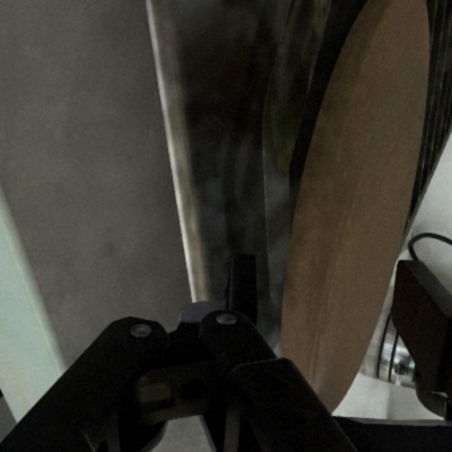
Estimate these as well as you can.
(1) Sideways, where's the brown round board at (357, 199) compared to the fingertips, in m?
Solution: Best guess: 0.017 metres to the right.
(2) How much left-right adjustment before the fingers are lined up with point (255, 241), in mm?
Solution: About 18 millimetres to the left.
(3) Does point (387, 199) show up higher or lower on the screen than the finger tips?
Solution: Point (387, 199) is higher in the shot.
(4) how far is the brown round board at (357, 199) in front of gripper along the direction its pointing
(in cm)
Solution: I'd say 3.8 centimetres.
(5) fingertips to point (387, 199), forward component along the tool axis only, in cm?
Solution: Approximately 9.1 centimetres.
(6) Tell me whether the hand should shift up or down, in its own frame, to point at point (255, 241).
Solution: The gripper should go down.
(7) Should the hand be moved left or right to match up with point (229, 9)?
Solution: Left for point (229, 9).
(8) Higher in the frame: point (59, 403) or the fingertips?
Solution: The fingertips are higher in the frame.
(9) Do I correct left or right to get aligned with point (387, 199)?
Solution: Easy: right.
